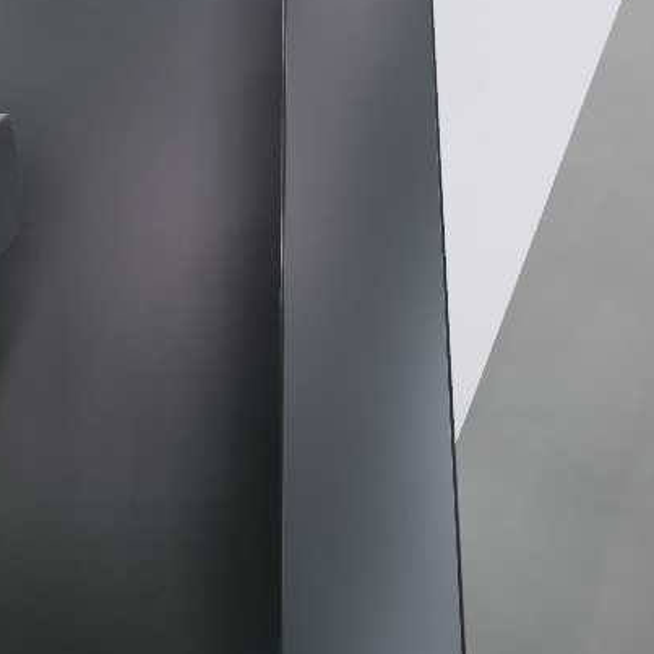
How far away does the spot at pixel (x=177, y=391) sit from the point where this was shot?
Answer: Depth: 0.111 m.
the camera and the spot at pixel (x=275, y=107) more than 0.22 m apart?
Answer: Nope
Depth estimate for the spot at pixel (x=60, y=406), please.
Answer: The spot at pixel (x=60, y=406) sits about 0.110 m away.
The spot at pixel (x=356, y=599) further away than the spot at pixel (x=528, y=224)?
Answer: Nope
